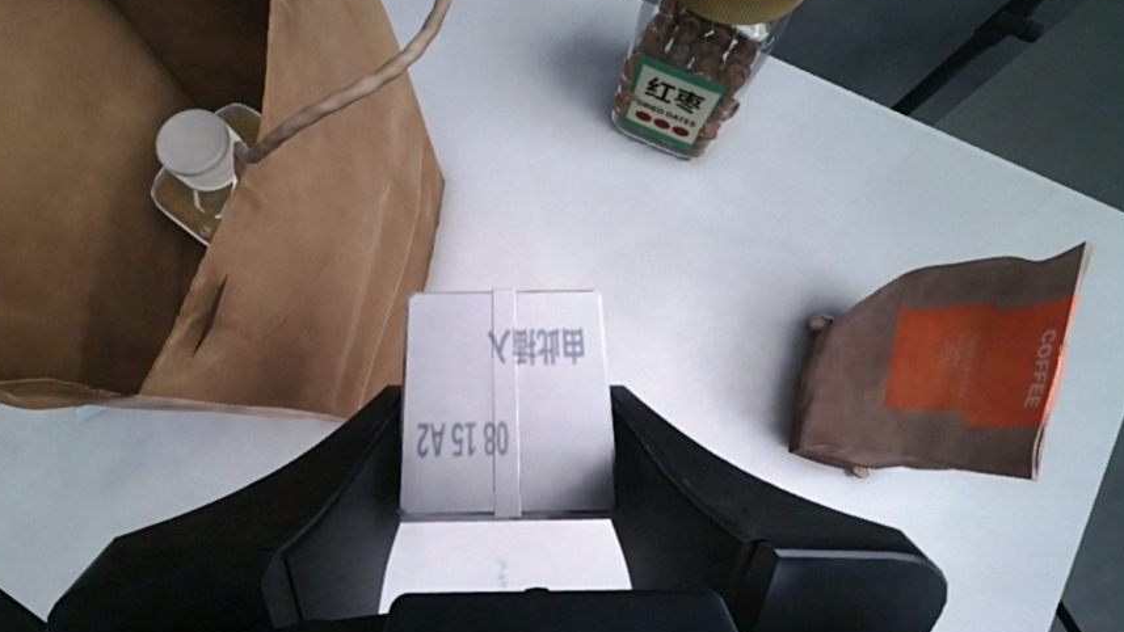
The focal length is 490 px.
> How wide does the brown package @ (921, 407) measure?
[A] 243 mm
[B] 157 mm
B
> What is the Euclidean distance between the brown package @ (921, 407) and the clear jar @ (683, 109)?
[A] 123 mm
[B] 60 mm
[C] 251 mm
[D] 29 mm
C
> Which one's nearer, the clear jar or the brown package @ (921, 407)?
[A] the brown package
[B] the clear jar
A
